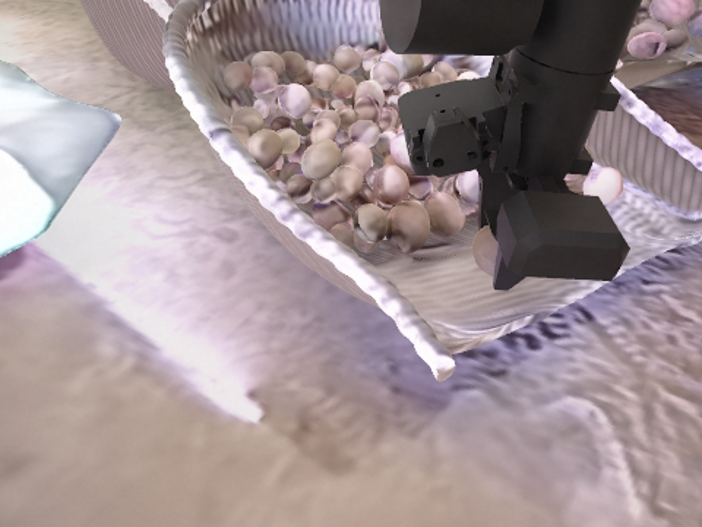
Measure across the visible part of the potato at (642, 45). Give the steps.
Actual size ≈ 5.5 cm
Edges: (627, 45), (666, 45)
Apparent size = 666 - 627 = 39 px
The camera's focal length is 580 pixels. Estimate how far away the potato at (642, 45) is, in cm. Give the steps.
Depth = focal length * actual size / apparent size = 580 * 5.5 / 39 = 81.8 cm
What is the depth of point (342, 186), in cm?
53.2
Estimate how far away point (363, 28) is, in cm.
78.7
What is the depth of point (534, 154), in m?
0.331
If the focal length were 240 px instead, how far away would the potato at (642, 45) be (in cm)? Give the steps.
Depth = focal length * actual size / apparent size = 240 * 5.5 / 39 = 33.8 cm
